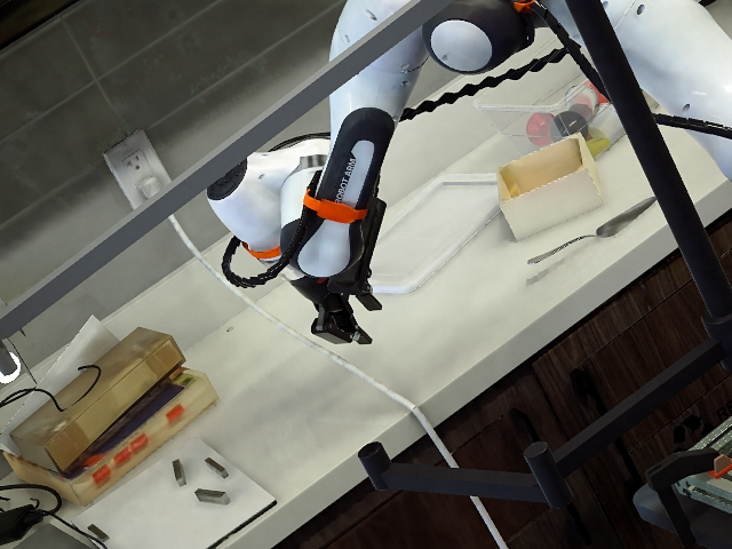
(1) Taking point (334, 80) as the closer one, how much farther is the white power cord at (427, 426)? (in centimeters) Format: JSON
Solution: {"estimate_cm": 84}
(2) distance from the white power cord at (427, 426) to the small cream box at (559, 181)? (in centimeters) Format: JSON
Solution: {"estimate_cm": 45}
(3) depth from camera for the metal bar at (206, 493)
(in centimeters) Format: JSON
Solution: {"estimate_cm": 299}
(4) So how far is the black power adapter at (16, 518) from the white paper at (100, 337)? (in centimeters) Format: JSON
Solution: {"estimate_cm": 30}
